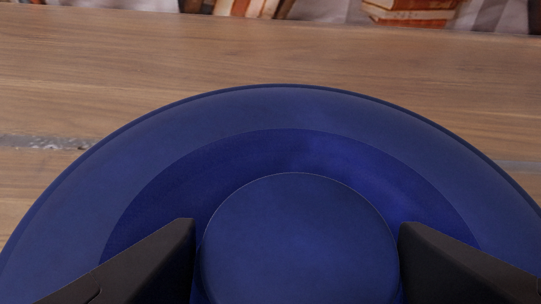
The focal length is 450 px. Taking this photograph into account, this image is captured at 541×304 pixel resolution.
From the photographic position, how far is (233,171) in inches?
5.18

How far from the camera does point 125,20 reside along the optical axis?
644 mm

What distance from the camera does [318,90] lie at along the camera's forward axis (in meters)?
0.16

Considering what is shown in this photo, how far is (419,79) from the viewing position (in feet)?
1.90

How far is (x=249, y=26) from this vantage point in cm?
64.5

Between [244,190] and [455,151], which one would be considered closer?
[244,190]

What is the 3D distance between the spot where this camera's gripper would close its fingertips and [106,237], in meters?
0.05

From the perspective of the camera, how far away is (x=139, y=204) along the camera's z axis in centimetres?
12.1

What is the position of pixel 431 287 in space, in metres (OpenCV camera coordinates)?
(0.033, 0.028, 0.091)

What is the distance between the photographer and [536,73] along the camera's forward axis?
1.963 feet

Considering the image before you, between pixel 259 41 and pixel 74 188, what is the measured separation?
20.59 inches

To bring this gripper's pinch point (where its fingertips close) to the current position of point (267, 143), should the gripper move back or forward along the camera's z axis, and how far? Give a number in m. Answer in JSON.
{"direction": "forward", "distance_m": 0.028}

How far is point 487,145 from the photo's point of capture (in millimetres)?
506

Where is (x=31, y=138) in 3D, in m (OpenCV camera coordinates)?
(-0.259, -0.015, 0.487)

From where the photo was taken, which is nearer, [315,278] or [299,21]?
[315,278]

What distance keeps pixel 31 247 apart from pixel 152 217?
0.102ft

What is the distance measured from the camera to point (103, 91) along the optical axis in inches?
21.32

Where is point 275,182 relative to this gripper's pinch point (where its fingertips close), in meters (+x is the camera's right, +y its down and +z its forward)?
(-0.003, -0.014, 0.001)

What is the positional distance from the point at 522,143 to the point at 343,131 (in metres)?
0.46

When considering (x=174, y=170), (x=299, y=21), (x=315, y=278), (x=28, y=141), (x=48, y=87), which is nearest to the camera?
(x=315, y=278)

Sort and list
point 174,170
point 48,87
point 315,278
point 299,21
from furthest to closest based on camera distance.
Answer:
point 299,21 > point 48,87 > point 174,170 > point 315,278

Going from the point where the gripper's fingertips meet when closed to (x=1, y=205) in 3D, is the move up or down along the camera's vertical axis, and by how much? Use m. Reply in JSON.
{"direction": "down", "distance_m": 0.030}

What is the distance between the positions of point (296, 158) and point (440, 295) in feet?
0.20

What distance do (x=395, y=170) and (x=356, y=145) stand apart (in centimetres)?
1.4

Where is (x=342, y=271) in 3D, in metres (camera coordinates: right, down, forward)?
(0.015, 0.026, 0.096)

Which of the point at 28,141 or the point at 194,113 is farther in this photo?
the point at 28,141
